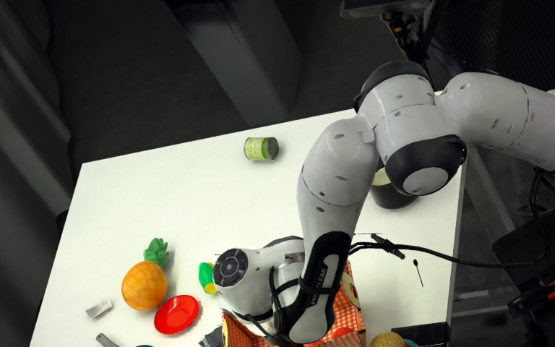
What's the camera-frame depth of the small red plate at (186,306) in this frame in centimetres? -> 355 centimetres
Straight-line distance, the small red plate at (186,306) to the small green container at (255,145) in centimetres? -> 39 centimetres
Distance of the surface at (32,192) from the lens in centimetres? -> 498 centimetres
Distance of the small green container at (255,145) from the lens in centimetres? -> 372 centimetres
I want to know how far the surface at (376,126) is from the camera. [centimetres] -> 269 centimetres
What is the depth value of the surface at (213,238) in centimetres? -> 365 centimetres
